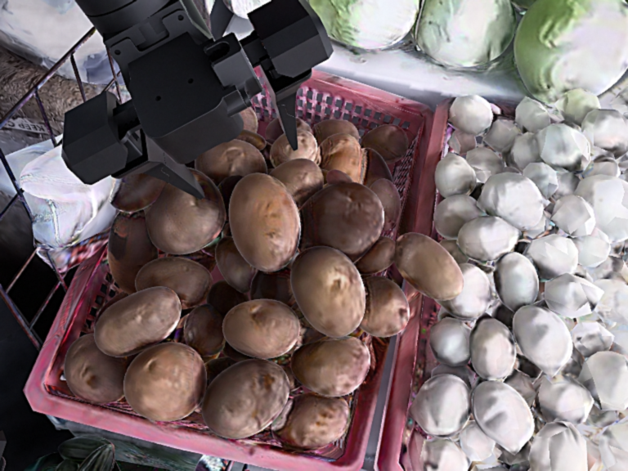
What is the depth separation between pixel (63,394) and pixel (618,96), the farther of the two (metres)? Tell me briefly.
Roughly 0.158 metres farther from the camera.

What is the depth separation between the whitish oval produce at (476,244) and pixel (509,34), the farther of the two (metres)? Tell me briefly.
Roughly 0.148 metres farther from the camera.

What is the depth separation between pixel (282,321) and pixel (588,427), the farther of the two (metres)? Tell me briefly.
Roughly 0.067 metres farther from the camera.

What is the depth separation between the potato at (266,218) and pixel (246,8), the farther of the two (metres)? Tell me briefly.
Roughly 0.213 metres farther from the camera.

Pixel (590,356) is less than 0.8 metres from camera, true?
yes

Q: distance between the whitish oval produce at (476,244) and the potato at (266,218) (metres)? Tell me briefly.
Best guess: 0.196 metres.

